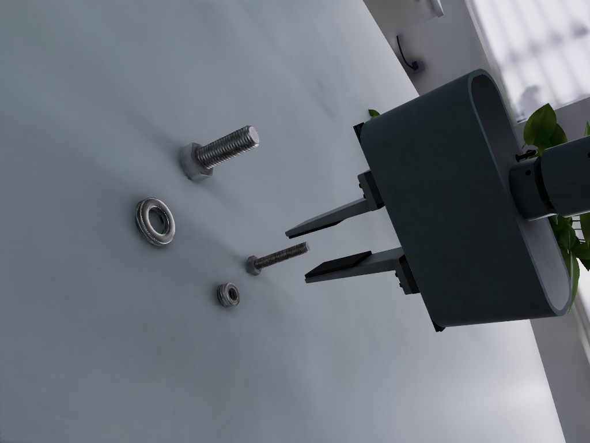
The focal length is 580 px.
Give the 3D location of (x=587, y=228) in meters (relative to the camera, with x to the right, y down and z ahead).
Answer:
(0.481, 0.011, 0.947)

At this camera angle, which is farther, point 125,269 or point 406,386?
point 406,386

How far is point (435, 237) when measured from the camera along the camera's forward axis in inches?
14.73

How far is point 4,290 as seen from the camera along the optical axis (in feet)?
0.989

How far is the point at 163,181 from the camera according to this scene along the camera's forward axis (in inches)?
17.89

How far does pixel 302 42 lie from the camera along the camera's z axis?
2.878 feet

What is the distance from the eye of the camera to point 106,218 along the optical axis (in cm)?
38.5

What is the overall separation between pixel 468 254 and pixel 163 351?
0.212 metres

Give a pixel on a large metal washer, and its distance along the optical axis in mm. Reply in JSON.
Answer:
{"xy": [150, 202], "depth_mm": 420}

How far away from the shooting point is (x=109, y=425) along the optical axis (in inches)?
13.04

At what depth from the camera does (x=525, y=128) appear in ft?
3.207

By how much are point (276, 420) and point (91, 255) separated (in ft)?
0.716

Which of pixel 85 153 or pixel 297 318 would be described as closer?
pixel 85 153

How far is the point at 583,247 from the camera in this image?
41.57 inches

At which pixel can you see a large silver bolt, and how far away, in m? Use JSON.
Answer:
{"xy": [198, 157], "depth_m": 0.482}

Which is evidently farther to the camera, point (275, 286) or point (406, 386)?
point (406, 386)

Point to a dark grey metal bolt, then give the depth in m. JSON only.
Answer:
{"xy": [252, 266], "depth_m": 0.517}

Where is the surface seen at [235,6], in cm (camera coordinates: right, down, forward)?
(-7.2, -26.1, 69.8)

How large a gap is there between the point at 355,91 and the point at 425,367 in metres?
0.501

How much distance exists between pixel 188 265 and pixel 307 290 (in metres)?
0.196
